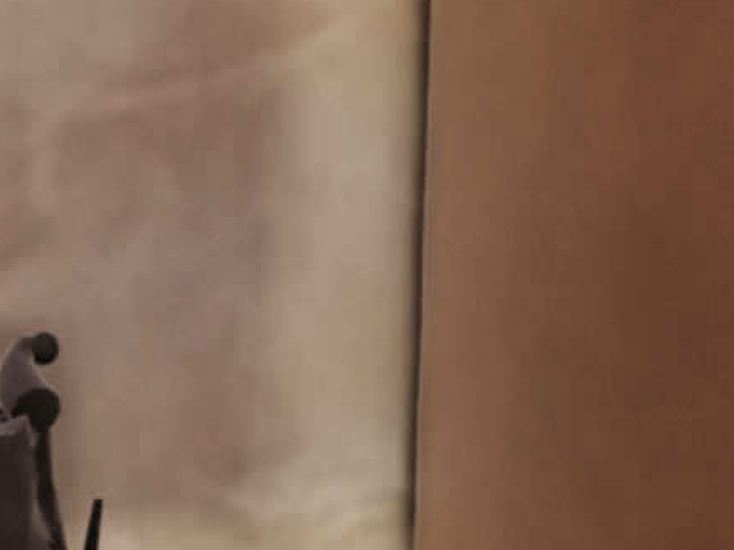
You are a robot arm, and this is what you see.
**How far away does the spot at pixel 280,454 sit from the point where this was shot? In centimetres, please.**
I'd estimate 10 centimetres.

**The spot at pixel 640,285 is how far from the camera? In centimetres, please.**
It's 7 centimetres away.

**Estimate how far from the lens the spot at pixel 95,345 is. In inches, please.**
Approximately 4 inches.

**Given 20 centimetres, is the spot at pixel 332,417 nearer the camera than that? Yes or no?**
yes

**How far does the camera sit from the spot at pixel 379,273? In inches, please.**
Its depth is about 4 inches.

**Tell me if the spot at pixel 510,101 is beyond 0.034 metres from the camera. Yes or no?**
yes

